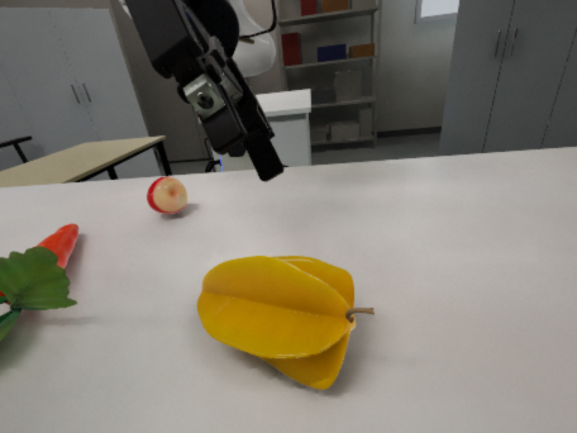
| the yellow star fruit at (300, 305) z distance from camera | 17.6 cm |
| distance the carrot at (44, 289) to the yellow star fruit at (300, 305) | 21.1 cm |
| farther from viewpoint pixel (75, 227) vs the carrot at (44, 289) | pixel (75, 227) |
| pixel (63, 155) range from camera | 124.3 cm |
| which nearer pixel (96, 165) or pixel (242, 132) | pixel (242, 132) |
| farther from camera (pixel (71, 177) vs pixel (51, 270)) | pixel (71, 177) |
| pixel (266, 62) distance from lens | 71.0 cm |
